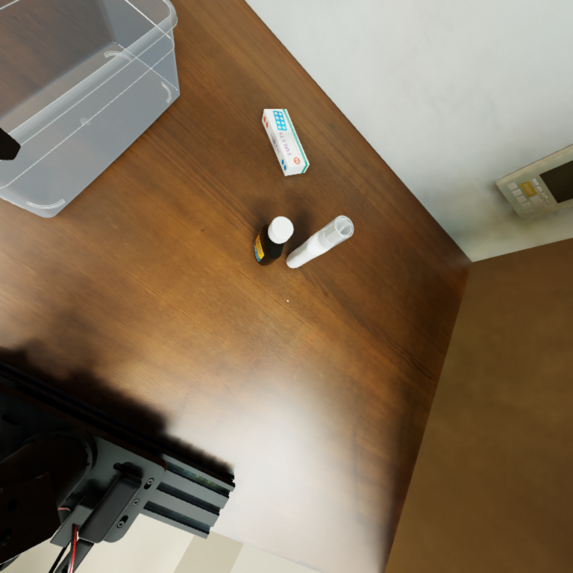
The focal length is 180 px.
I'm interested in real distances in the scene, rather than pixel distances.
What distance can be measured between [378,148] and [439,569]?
83.6 centimetres

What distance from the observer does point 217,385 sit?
0.281m

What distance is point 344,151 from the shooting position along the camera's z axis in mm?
447

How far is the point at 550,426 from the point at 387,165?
0.607 m

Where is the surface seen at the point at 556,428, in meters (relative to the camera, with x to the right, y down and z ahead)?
(0.420, 0.221, 0.285)

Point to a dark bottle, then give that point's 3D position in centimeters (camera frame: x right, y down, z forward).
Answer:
(262, 253), at (-3.8, -5.2, 28.5)

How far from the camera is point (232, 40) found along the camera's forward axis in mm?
375

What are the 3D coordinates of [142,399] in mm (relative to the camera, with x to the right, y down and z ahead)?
(-194, 152, 246)

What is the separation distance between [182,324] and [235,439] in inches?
7.60

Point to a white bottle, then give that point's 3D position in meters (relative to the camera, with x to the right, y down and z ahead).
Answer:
[304,256], at (0.027, -0.047, 0.283)

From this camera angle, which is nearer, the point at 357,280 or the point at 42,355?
the point at 42,355

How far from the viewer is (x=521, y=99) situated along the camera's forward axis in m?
0.315

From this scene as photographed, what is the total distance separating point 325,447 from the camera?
32.9 cm

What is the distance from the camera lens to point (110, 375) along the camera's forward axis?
23.8 centimetres

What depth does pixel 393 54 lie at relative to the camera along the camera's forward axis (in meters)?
0.350

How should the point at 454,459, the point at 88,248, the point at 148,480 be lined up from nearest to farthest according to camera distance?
the point at 148,480, the point at 88,248, the point at 454,459

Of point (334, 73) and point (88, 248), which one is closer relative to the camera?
point (88, 248)

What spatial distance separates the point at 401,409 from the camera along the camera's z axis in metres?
0.402

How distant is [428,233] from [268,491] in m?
0.684
